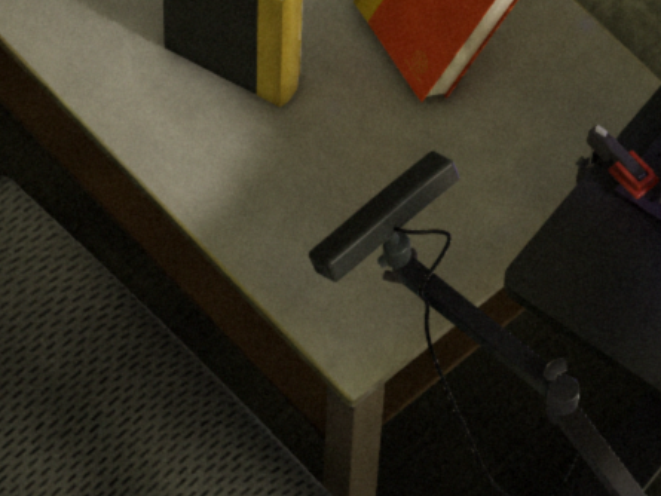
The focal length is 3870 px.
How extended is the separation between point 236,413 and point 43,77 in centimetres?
47.8

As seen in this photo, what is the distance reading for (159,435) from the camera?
173.01 inches

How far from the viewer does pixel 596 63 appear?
4.61 metres

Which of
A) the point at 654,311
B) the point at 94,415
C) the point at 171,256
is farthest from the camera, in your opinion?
the point at 171,256

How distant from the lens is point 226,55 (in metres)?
4.54

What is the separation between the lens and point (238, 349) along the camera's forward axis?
15.511ft

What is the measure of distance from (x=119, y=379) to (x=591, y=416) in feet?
2.40

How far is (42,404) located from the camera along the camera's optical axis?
4425 millimetres

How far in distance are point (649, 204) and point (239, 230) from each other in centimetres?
55.0

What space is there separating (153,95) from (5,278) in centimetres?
28.1

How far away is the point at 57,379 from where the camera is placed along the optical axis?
4442mm

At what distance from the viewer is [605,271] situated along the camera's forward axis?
416.2cm

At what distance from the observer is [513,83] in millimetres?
4593

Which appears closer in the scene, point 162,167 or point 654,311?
point 654,311

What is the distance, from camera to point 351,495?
4.72 metres

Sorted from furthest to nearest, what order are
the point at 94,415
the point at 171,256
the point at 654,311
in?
the point at 171,256, the point at 94,415, the point at 654,311

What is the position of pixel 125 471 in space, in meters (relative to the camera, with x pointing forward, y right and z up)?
(4.373, -0.232, -0.253)

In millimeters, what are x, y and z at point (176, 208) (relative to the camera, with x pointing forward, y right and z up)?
(4511, -180, 46)

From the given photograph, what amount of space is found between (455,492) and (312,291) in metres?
0.49

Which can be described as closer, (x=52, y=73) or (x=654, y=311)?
(x=654, y=311)

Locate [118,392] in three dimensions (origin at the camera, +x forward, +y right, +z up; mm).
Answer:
(4426, -243, -166)

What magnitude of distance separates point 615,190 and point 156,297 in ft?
3.07
